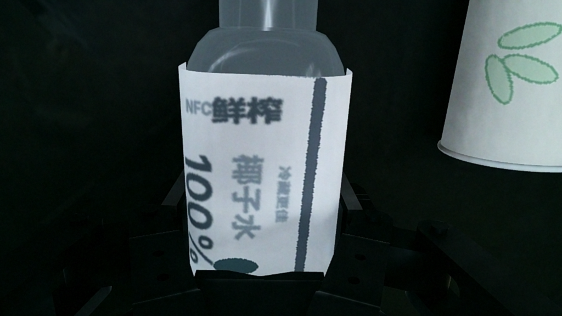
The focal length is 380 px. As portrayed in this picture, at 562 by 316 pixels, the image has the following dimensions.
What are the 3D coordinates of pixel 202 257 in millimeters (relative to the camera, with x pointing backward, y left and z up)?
(-126, 27, -34)

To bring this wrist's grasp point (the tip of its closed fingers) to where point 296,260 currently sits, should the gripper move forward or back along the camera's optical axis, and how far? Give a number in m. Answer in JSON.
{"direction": "back", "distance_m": 0.031}

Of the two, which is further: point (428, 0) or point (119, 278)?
point (428, 0)

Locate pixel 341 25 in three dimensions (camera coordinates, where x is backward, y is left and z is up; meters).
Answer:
(-0.193, -0.031, 0.068)

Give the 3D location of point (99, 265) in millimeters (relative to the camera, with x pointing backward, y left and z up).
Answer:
(-106, 51, -31)

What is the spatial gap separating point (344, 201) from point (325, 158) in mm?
22

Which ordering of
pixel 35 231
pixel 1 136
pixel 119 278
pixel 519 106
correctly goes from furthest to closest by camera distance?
pixel 35 231
pixel 1 136
pixel 519 106
pixel 119 278

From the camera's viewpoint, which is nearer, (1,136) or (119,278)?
(119,278)

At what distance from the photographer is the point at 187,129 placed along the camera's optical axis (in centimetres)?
11.3

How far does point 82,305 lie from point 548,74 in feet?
0.592

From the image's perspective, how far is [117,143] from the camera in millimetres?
213

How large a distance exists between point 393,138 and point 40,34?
0.195 m

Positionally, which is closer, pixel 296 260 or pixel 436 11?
pixel 296 260

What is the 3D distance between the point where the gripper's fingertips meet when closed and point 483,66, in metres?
0.108

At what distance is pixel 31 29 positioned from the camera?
0.190 metres

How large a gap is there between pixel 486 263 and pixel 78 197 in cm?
21.6

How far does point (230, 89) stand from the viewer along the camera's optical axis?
10.5cm

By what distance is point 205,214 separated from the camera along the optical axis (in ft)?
0.392

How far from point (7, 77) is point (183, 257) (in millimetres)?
180

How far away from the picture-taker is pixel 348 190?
13.6 cm

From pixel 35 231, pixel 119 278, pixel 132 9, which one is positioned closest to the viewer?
pixel 119 278

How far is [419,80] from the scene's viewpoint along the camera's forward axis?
0.204 m

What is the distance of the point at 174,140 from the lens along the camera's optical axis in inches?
8.39

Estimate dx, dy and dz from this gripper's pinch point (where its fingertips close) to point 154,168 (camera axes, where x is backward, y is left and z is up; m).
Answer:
(-0.063, 0.067, 0.009)

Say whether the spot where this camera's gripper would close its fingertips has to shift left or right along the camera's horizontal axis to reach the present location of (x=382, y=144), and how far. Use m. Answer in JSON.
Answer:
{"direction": "right", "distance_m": 0.065}

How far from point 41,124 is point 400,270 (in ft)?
0.657

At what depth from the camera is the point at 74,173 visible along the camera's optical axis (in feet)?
0.718
